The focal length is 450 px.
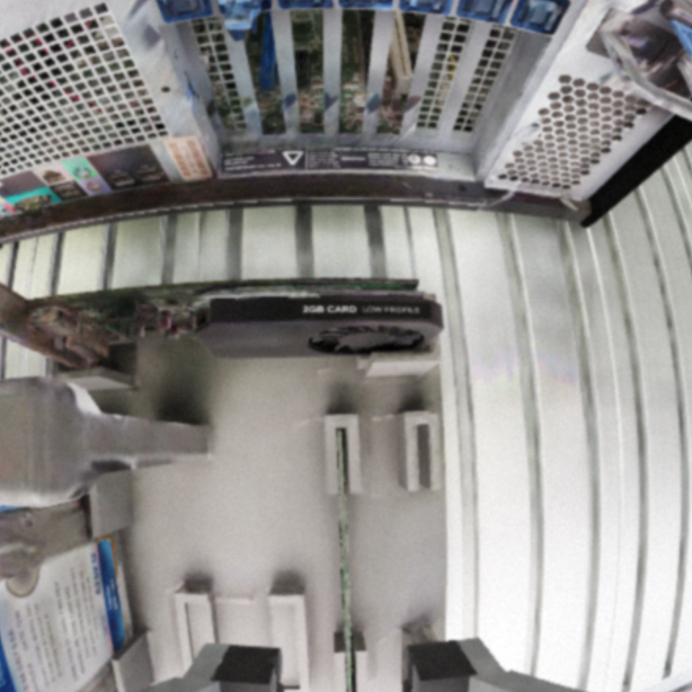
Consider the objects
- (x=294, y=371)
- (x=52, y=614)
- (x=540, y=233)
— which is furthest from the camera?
(x=540, y=233)

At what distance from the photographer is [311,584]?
199mm

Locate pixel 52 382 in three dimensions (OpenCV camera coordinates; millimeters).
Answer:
(-65, 6, 85)

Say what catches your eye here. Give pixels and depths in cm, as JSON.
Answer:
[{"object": "green memory stick", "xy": [339, 435], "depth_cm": 18.7}, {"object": "gpu", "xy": [163, 308], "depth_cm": 15.8}]

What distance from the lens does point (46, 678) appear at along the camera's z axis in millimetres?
104

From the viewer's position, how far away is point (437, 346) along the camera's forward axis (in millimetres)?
188

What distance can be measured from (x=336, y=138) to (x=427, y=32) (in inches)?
3.47

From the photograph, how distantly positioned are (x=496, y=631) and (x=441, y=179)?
25.5 cm

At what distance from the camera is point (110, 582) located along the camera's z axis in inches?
6.84

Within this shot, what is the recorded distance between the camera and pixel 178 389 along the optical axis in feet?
0.71

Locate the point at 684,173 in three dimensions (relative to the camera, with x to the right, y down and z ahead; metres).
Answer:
(0.279, -0.155, 0.281)

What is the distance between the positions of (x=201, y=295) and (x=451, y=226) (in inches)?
6.33

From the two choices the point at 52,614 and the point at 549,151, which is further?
the point at 549,151

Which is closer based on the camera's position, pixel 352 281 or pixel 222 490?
pixel 352 281

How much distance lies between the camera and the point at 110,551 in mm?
182

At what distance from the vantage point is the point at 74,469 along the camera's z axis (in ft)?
0.29

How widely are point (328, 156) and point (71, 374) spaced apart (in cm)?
17.5

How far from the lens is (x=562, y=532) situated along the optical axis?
0.22 m
